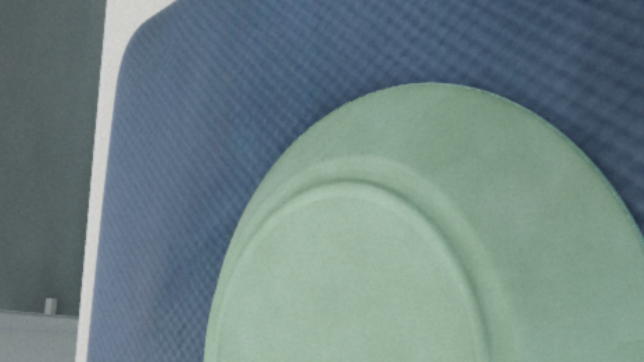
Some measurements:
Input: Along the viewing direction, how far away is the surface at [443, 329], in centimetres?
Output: I'd say 16.8 centimetres.
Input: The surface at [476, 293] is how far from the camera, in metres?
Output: Roughly 0.163 metres.
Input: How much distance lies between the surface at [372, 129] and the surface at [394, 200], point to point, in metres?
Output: Looks like 0.034 metres.
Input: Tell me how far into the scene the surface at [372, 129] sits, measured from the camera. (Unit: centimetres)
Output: Estimated at 21.3 centimetres.
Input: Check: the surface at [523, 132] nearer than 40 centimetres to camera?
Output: Yes
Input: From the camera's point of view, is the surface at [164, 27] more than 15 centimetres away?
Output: Yes
